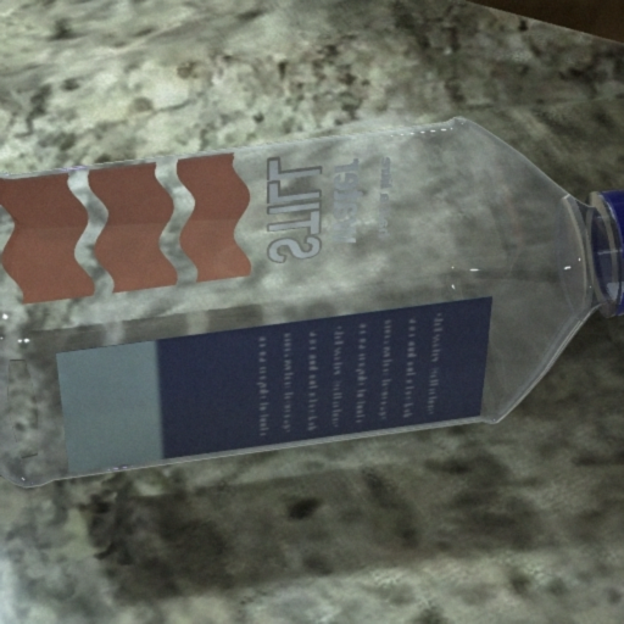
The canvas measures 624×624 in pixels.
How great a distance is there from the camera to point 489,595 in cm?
54.4

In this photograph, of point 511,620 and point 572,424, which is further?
point 572,424

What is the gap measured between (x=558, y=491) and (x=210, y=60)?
0.182 meters

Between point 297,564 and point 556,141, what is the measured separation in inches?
6.46

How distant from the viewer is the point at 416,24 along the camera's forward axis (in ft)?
2.233

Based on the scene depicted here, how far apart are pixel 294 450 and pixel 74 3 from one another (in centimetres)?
18.2

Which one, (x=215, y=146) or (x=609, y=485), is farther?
(x=215, y=146)

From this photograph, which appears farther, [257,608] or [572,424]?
[572,424]

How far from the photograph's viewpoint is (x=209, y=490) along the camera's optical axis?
0.564 m

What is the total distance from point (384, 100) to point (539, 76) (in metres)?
0.047

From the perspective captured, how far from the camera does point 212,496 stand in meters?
0.563

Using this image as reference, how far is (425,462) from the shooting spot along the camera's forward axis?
0.571 metres

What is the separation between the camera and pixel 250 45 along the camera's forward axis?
2.209 feet

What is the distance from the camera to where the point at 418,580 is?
21.53 inches

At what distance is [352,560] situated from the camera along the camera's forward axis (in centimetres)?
55.1

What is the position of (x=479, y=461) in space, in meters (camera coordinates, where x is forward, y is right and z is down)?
(0.571, 0.042, 0.037)

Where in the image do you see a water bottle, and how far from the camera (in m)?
[150, 252], 0.536 m

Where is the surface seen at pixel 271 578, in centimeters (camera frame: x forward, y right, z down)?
(54.7, -1.0, 6.4)
